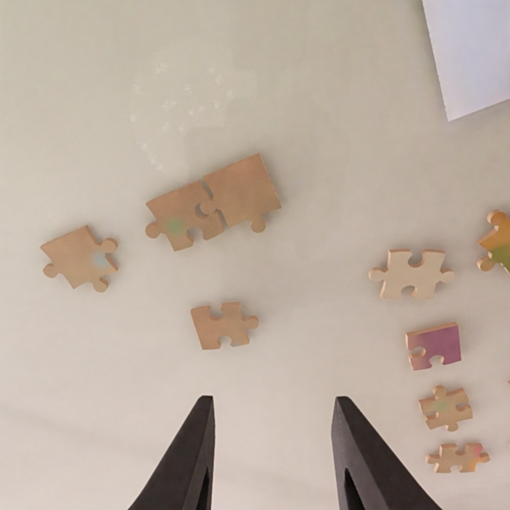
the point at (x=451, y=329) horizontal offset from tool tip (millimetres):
64 right
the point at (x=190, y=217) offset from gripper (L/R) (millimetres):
24 left
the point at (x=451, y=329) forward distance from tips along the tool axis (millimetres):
40
